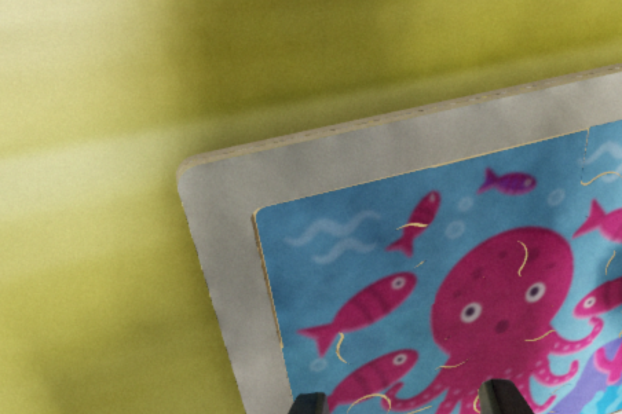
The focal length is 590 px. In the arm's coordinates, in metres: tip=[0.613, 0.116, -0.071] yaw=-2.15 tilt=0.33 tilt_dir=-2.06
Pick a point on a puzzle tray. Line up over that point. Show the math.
Puzzle tray: pixel (234, 241)
Going straight down, the gripper lands at: (372, 341)
Gap right in the image ≈ -0.021 m
Gap up in the image ≈ 0.030 m
Image right, in the arm's axes = (cos(yaw), sin(yaw)) = (cos(-2.15), sin(-2.15)) = (-0.547, -0.837)
Image up, in the arm's axes = (-sin(yaw), cos(yaw)) = (0.837, -0.547)
Move = gap right · image right + gap up · image up = -0.021 · (-0.547, -0.837) + 0.030 · (0.837, -0.547) = (0.037, 0.001) m
Target = tip + move = (0.613, 0.116) + (0.037, 0.001) = (0.650, 0.117) m
Distance to move = √(0.037² + 0.001²) = 0.037 m
Lined up already (within 0.02 m)? 0.037 ≥ 0.02, so no
